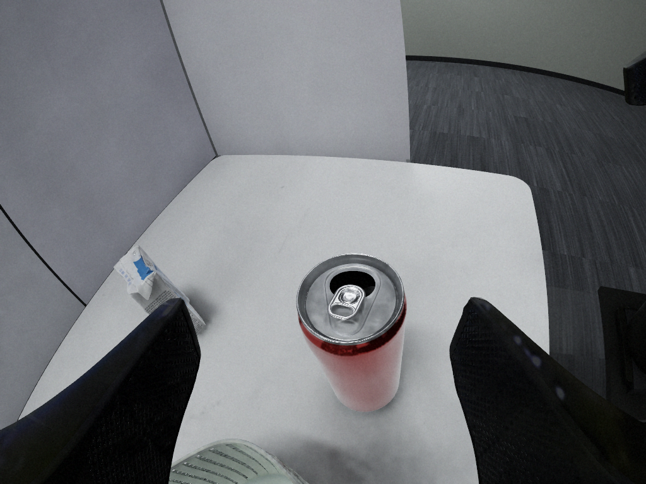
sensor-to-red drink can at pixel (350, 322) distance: 15 centimetres
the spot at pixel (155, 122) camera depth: 46 centimetres
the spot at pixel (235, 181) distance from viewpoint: 53 centimetres
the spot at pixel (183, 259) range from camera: 41 centimetres
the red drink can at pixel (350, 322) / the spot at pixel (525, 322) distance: 23 centimetres
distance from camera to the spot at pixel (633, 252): 100 centimetres
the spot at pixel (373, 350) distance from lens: 14 centimetres
